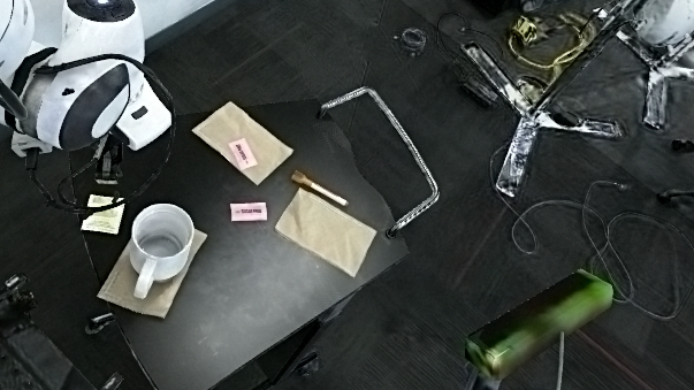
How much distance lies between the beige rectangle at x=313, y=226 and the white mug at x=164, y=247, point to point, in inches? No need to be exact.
10
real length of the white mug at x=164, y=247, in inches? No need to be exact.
5
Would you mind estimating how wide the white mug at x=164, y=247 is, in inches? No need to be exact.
3
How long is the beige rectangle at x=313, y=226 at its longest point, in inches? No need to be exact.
6
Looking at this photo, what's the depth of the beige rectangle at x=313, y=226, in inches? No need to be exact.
44
